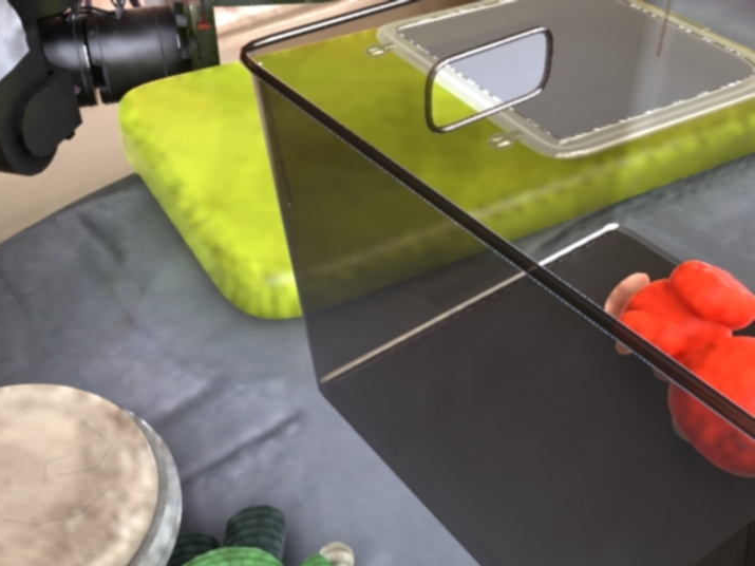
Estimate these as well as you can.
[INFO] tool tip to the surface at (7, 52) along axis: 0.347 m
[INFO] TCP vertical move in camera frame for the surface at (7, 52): up
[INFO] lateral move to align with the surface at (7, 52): 0.172 m to the left
